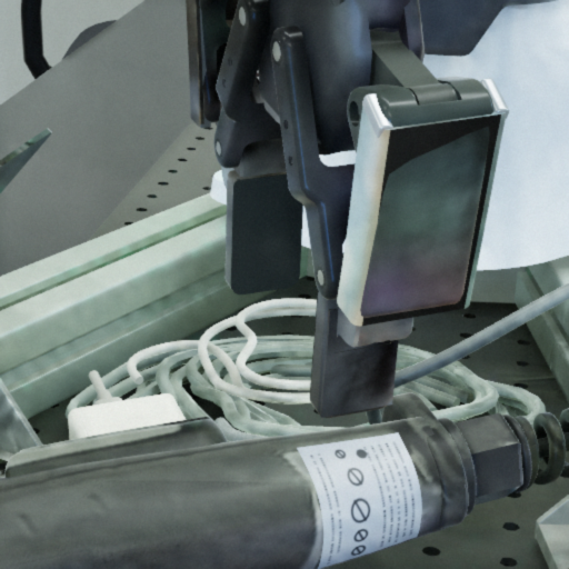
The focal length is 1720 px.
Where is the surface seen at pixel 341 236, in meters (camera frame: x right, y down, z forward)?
(0.014, -0.012, 0.425)

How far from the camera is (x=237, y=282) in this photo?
50.8 cm

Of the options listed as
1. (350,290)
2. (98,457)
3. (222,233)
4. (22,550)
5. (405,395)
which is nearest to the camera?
(350,290)

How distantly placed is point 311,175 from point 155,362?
265mm

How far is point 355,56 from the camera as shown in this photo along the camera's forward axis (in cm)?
40.1

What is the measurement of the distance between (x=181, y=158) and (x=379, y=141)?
0.616 meters

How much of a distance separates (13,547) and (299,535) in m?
0.081

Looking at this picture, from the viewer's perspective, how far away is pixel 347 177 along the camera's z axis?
0.425 meters

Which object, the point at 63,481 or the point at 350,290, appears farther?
the point at 63,481

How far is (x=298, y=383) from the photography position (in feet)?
2.011

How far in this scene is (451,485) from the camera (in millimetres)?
511

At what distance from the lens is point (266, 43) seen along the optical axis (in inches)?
17.69

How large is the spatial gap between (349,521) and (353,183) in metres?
0.139

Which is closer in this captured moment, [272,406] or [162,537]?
[162,537]

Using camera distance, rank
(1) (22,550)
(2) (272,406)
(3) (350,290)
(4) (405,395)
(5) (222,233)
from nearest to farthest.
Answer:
1. (3) (350,290)
2. (1) (22,550)
3. (4) (405,395)
4. (2) (272,406)
5. (5) (222,233)

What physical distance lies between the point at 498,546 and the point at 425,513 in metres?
0.069

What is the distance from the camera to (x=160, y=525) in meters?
0.482

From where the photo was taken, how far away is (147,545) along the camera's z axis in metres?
0.479

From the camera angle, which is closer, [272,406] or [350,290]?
[350,290]

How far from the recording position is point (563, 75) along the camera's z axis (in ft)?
2.266

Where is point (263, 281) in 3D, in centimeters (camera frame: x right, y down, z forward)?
(-0.6, -0.1, 51.1)

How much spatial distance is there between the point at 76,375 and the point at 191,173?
0.316 m

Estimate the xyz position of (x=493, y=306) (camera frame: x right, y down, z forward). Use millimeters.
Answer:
(96, 10, 791)
